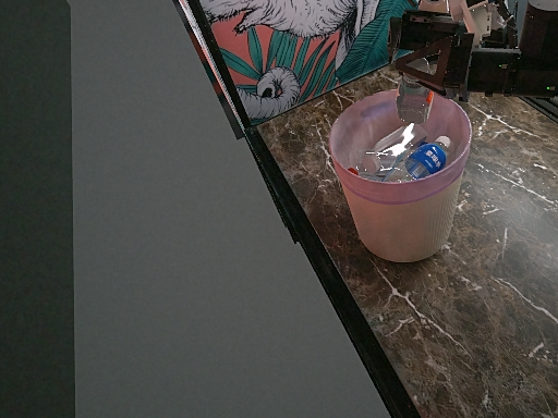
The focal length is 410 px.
<question>What distance separates the surface at column 24, row 234 from the camera? (in centimetres)</question>
<answer>197.7</answer>
<question>What depth does the camera see the bin near column 380, row 223 at? (in centimetres)</question>
<answer>79.1</answer>
<question>What distance separates the clear plastic bottle near column 417, row 100 from the camera? (in centimetres)</question>
<answer>63.8</answer>
<question>Give me the difference in range between the surface at column 190, row 0 and the surface at column 459, row 321, the first being farther. (in centimetres)</question>
<answer>27.8</answer>
<question>From the camera, how far is the surface at column 533, row 0? (in centimetres)</question>
<answer>42.8</answer>
<question>How far back is the surface at column 502, row 40 relative to the surface at column 372, row 280, as seen by the camera? (in centimetres)</question>
<answer>20.3</answer>
<question>Find the distance between the surface at column 393, row 28 and the camera. (in centimetres)</question>
<answer>69.2</answer>
